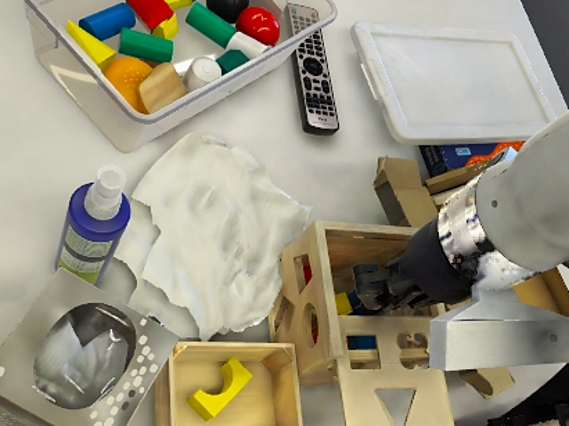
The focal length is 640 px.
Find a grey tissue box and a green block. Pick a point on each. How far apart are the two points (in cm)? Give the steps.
Grey tissue box: pixel (74, 328), depth ~ 50.2 cm
Green block: pixel (130, 47), depth ~ 74.3 cm
Gap in the image plane ~ 31.1 cm
Depth gap = 74.3 - 50.2 = 24.1 cm
Total distance = sqrt(gap in the image plane**2 + depth gap**2) = sqrt(31.1**2 + 24.1**2) = 39.3 cm
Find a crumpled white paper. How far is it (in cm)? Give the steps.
Position in the image: (226, 264)
Edge pixels: (146, 174), (278, 292)
Apparent size = sqrt((278 - 146)**2 + (292 - 174)**2) = 177 px
True size ~ 19.6 cm
Depth = focal length * true size / apparent size = 640 * 19.6 / 177 = 70.9 cm
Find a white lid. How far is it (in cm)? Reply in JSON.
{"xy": [478, 100], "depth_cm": 96.4}
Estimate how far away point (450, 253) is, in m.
0.479
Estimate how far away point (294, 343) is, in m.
0.662
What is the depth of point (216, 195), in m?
0.722
